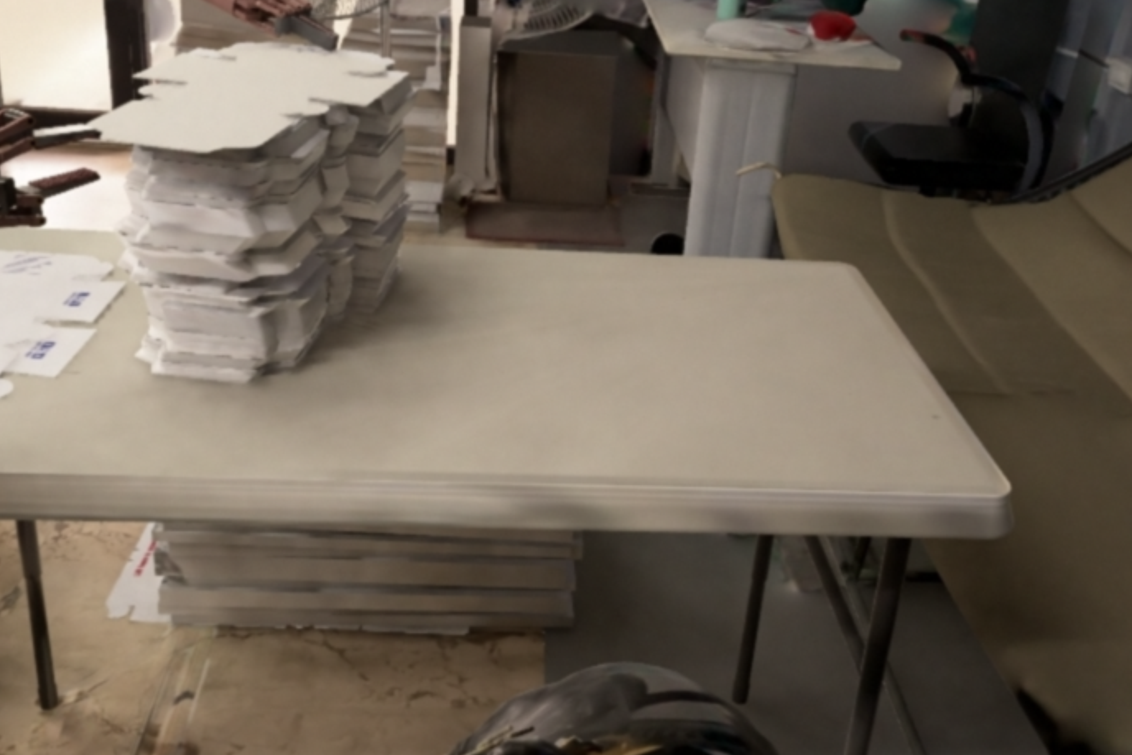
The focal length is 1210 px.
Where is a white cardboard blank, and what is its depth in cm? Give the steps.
Location: (214, 107)
Edge pixels: (112, 110), (399, 80)
Size in the image = √((399 − 112)² + (110 − 80)²) = 289 px
Real size ≈ 31.5 cm
Depth = focal length × real size ÷ size in the image = 1210 × 31.5 ÷ 289 = 131.9 cm
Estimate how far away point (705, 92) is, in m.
3.13
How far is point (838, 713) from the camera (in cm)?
195.0
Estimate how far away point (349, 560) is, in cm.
198.4
